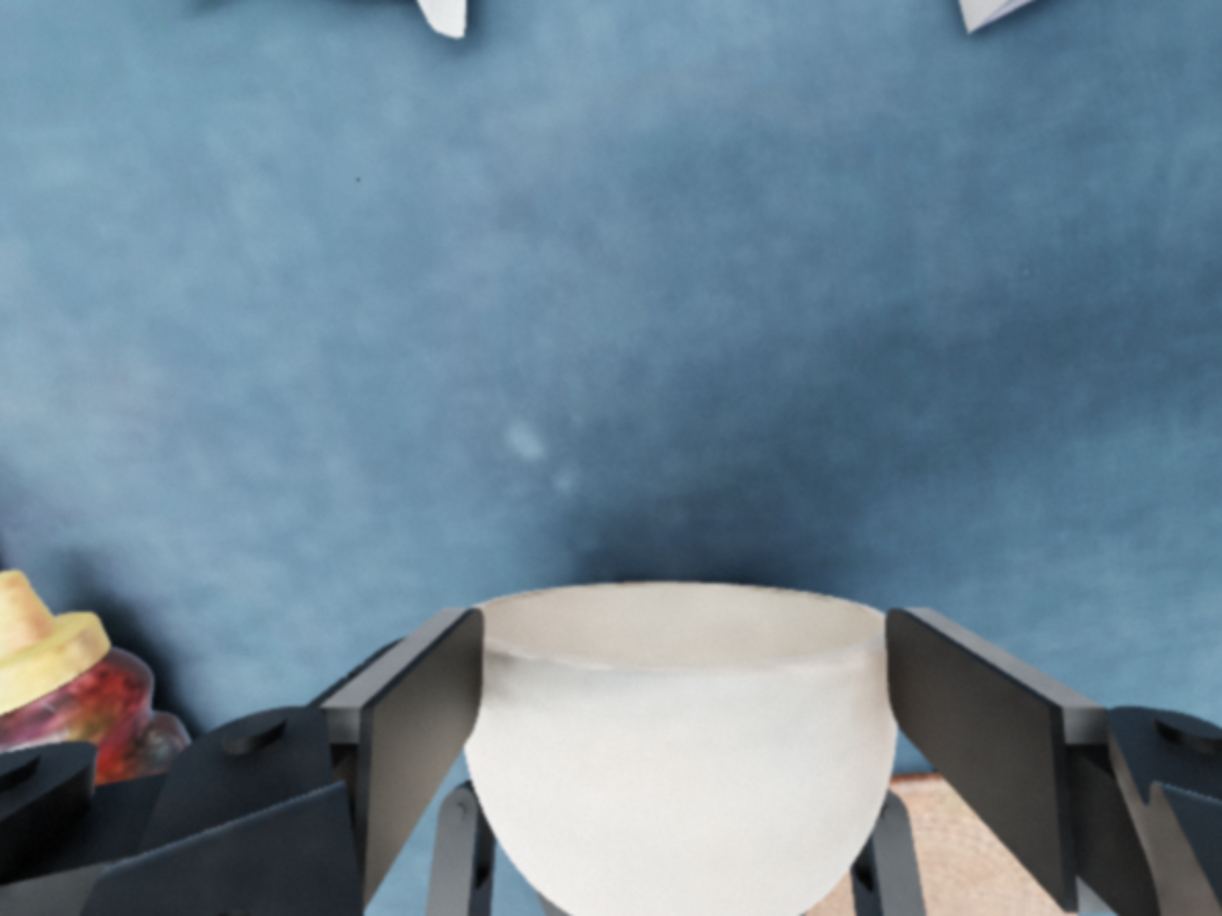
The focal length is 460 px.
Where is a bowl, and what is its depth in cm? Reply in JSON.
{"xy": [721, 773], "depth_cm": 7.4}
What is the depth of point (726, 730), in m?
0.075
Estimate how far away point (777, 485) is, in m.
0.177
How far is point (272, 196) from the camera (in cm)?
15.7
